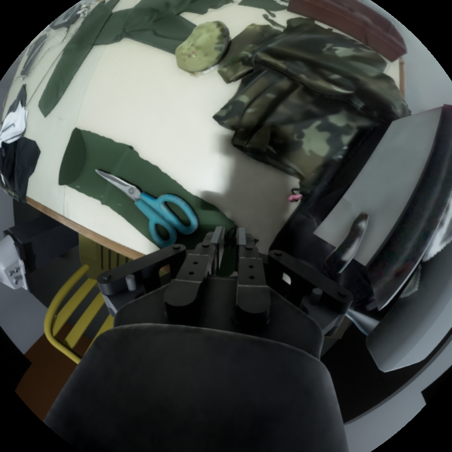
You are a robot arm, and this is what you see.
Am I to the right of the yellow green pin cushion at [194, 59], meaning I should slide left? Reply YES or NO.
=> YES
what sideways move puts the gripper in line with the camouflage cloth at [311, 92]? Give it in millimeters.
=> Around 102 mm to the right.
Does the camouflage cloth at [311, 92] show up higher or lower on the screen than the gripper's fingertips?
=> In the photo, the camouflage cloth at [311, 92] appears higher than the gripper's fingertips.
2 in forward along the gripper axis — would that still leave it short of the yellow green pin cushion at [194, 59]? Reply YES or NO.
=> YES
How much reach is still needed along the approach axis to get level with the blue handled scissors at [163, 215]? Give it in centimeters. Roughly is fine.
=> Roughly 10 cm ahead of the tips.
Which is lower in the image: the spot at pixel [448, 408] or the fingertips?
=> The spot at pixel [448, 408] is lower in the image.
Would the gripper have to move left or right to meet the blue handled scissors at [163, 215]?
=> I'm going with left.
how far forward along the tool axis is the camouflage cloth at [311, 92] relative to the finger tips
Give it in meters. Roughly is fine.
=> About 0.09 m along the axis.
